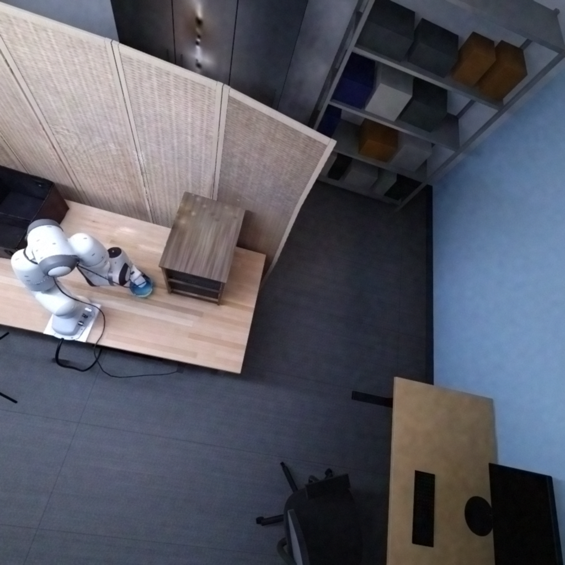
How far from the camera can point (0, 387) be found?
6.957ft

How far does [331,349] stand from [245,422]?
93.7 cm

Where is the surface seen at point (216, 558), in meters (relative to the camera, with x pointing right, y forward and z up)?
(-0.437, 2.105, -1.832)

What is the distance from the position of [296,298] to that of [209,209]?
1.496 m

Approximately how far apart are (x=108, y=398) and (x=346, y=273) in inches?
88.19

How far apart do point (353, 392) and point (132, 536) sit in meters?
1.833

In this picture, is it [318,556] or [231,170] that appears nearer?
[231,170]

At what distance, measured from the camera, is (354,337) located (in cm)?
289.2

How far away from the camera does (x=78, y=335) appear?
5.306 ft

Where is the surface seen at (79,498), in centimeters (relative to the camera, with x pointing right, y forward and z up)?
(-129.8, 203.2, -138.3)

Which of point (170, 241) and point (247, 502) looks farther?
point (247, 502)

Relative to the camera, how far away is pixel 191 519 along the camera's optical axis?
7.027ft

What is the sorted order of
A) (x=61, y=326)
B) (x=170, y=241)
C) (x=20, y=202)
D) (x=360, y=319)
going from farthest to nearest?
(x=360, y=319) → (x=20, y=202) → (x=61, y=326) → (x=170, y=241)

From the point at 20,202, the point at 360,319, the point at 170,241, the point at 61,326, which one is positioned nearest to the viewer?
the point at 170,241

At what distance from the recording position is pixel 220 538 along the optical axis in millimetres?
2146

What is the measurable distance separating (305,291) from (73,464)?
2.117m

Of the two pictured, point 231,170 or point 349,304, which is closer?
point 231,170

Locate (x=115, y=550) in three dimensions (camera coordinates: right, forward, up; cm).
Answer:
(-104.8, 199.2, -168.2)

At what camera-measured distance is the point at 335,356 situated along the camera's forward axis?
278.5cm

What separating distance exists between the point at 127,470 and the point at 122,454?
10.5 centimetres

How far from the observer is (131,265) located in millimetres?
1598

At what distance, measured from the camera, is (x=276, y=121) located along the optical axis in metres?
1.158

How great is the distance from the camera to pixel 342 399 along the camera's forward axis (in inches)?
105.21
